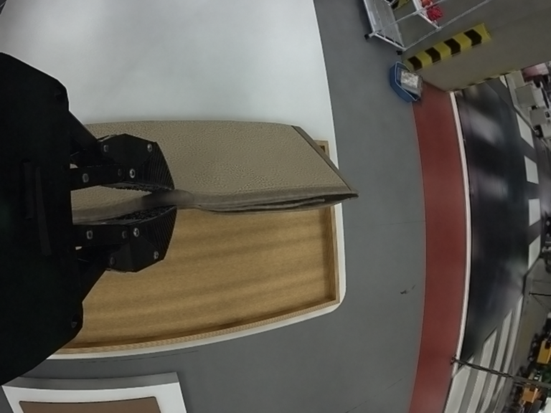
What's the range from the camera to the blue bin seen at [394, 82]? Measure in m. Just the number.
1.703
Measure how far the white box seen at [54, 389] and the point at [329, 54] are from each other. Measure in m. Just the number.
2.276
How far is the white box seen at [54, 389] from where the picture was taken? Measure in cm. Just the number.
67.6
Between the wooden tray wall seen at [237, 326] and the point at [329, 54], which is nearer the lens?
wooden tray wall seen at [237, 326]
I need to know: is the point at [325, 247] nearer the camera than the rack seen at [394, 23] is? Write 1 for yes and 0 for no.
1
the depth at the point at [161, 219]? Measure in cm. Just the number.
16.0
